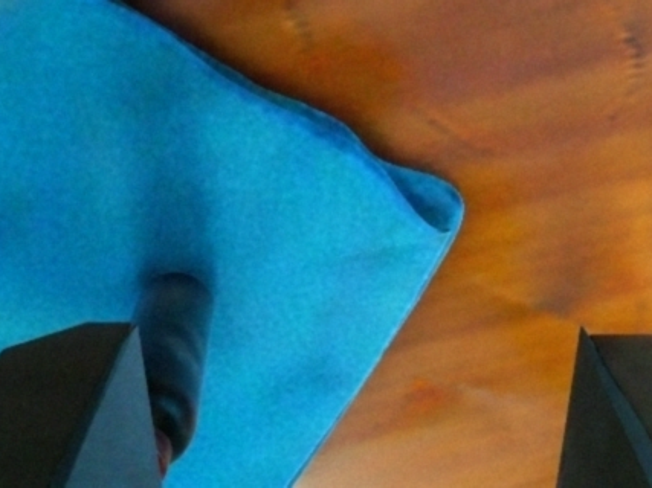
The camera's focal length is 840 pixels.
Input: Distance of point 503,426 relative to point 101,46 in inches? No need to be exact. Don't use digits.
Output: Five inches.
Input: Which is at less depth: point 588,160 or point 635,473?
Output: Point 635,473.
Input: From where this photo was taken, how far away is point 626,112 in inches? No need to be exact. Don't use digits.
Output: Seven inches.
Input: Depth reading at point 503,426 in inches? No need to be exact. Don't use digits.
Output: Eight inches.
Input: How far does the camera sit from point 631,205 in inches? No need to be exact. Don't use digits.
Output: Seven inches.
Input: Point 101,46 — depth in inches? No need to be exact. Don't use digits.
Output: Six inches.
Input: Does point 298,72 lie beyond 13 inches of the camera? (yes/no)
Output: No.
